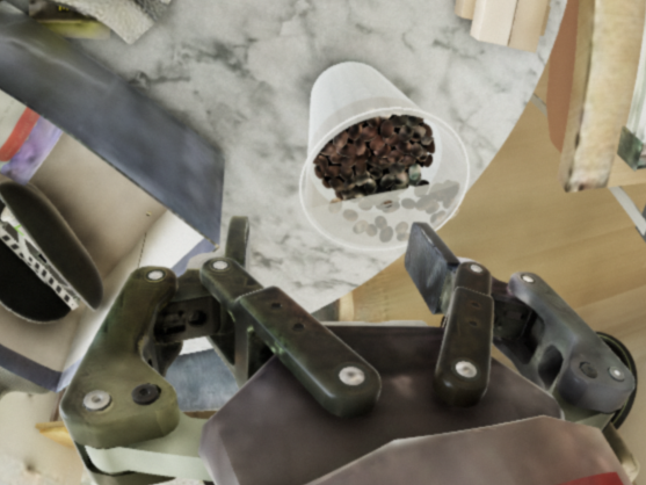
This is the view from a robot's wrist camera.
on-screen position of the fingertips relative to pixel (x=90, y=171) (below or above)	Below.
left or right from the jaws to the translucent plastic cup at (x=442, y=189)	Right.
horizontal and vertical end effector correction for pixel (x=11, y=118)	Left 20.9cm / up 4.3cm.
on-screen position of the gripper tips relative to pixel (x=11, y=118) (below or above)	Below.
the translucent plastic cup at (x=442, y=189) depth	21.6cm.
